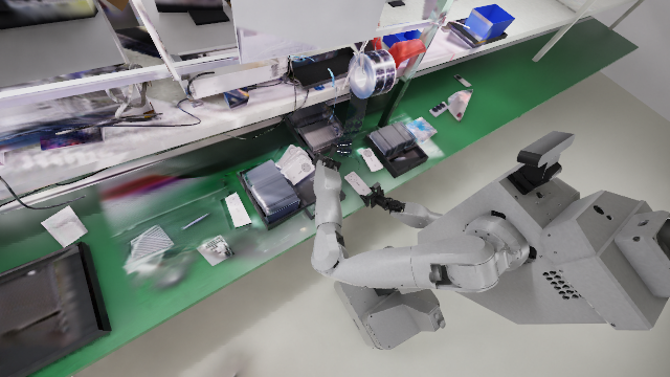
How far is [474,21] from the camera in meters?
1.626

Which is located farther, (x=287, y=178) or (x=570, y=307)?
(x=287, y=178)

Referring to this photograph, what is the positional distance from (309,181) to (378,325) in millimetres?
933

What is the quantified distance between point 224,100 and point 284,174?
0.490 metres

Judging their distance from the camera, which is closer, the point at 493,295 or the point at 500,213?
the point at 500,213

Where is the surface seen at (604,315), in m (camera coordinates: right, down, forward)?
(0.553, 0.261, 0.514)

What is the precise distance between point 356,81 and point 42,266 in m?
1.505

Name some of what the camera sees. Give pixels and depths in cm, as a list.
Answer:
- white slab [238, 216]: 123.9 cm

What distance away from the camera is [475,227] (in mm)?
688

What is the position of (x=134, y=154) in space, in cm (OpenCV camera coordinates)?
(-66.7, -11.3, 83.3)

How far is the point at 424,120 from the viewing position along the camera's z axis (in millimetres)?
1839

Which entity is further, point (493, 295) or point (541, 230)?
point (493, 295)

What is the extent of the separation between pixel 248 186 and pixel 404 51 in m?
1.020

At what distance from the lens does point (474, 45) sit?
158.8 cm

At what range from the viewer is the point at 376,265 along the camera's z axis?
71.0 cm

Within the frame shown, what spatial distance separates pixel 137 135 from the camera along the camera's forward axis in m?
0.844

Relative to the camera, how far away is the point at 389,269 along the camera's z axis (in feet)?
2.261

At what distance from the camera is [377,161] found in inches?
61.75
